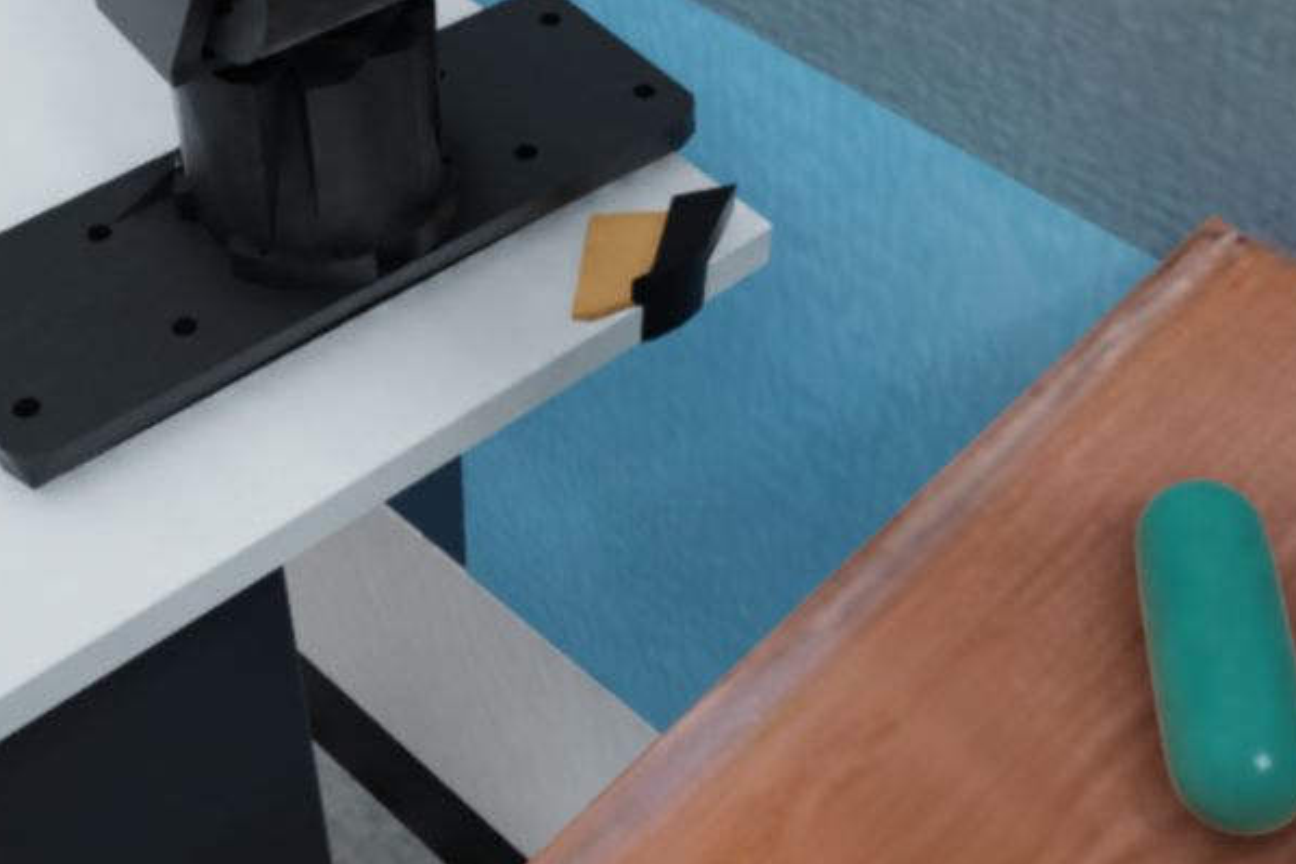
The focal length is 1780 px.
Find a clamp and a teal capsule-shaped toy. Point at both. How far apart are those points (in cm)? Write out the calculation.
Clamp: pixel (627, 245), depth: about 44.6 cm
Teal capsule-shaped toy: pixel (1240, 763), depth: about 30.3 cm
Gap in the image plane: about 13.7 cm
Depth gap = 44.6 - 30.3 = 14.3 cm
Total distance = sqrt(gap in the image plane^2 + depth gap^2) = sqrt(13.7^2 + 14.3^2) = 19.8 cm
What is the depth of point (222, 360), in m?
0.40
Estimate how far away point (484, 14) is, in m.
0.50
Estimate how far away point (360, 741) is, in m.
1.16
